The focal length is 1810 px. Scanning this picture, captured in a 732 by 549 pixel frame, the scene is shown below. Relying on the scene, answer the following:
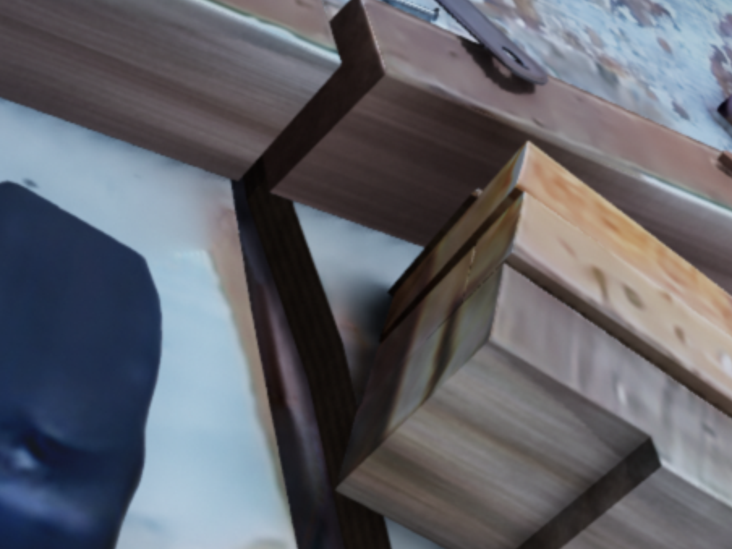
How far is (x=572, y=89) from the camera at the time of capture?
0.498 m

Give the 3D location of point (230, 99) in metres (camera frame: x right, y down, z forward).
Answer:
(-0.032, -0.042, 0.436)

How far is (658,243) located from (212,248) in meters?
0.108

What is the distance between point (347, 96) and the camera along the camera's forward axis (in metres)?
0.450

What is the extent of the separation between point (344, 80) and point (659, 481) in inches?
5.29

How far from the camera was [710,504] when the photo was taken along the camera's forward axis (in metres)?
0.385

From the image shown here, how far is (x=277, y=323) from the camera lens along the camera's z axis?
45.8 centimetres

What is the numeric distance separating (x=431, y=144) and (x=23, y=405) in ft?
0.532

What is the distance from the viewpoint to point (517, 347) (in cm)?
37.5

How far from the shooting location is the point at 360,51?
0.452 metres

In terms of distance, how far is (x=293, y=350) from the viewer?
45.4 centimetres

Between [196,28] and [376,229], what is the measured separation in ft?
0.286

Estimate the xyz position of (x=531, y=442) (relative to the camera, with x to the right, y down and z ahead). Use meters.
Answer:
(0.036, 0.036, 0.388)

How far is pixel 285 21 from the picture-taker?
43.1 cm

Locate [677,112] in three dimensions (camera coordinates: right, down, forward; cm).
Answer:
(11.0, -5.7, 64.9)

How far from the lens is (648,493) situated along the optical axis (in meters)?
0.385

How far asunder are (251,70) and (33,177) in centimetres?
5.8

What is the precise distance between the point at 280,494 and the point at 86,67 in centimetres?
11.0
